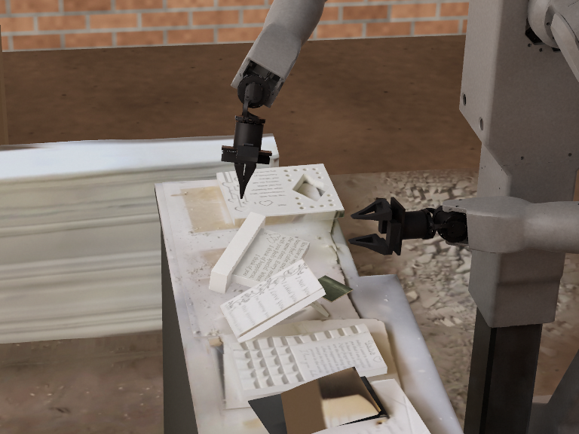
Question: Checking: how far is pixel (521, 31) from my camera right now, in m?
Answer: 3.00m.

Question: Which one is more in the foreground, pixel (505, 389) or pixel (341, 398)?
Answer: Pixel (341, 398).

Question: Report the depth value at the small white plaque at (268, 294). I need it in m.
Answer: 2.97m.

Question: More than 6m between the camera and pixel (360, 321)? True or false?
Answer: False.

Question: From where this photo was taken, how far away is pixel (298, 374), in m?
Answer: 2.81m.

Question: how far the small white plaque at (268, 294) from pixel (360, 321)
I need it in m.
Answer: 0.19m.

